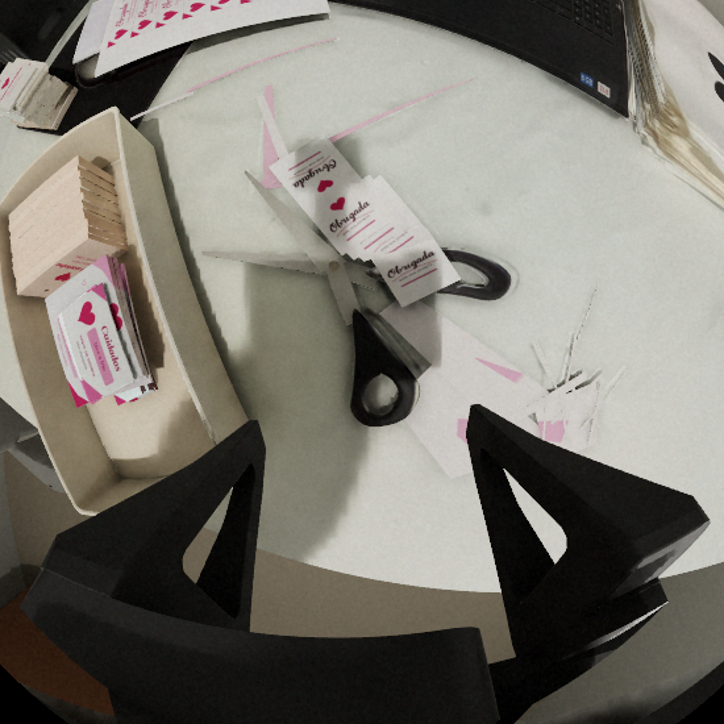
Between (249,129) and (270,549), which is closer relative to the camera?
(249,129)

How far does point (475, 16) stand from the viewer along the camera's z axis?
0.19 metres

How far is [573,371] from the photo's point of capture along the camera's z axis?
241 millimetres

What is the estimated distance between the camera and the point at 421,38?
0.20m

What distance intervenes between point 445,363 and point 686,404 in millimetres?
271

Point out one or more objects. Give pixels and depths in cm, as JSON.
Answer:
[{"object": "black handled scissors", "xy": [342, 270], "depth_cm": 22.4}]

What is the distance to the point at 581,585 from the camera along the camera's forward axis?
0.158 ft

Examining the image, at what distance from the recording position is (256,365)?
23.6cm

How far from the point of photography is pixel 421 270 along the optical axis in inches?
8.56

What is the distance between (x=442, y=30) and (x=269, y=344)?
304 mm

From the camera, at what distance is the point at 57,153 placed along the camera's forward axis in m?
0.16

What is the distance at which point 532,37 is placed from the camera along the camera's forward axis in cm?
19.1

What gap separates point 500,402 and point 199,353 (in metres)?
0.20

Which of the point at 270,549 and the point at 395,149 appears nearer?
the point at 395,149

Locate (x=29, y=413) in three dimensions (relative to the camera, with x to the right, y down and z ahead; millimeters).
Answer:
(-325, 67, 239)

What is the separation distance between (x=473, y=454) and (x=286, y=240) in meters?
0.18

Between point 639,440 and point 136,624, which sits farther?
point 639,440

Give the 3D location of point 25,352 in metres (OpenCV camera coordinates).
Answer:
(-0.244, 0.005, 0.177)
